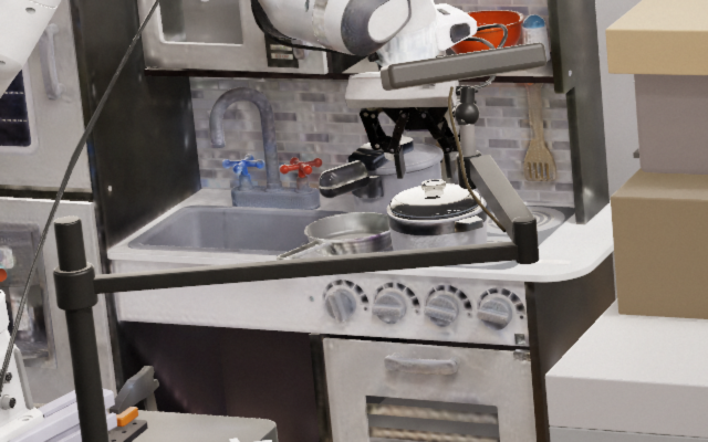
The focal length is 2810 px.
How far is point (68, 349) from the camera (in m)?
3.76
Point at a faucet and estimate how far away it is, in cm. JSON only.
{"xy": [261, 103], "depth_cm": 376.5}
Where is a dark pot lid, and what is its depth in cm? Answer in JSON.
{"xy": [419, 200], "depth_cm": 351.5}
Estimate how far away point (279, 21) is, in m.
3.34
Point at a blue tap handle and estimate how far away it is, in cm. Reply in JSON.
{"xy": [243, 171], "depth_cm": 381.8}
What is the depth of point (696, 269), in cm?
263.2
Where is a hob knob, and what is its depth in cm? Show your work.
Location: (343, 303)
Endpoints: (329, 293), (351, 316)
Apparent size = sqrt((351 - 329)^2 + (316 - 293)^2) = 32 px
Actual size ≈ 4.1 cm
Distance = focal length * actual size / apparent size = 2810 * 4.1 / 32 = 360.0 cm
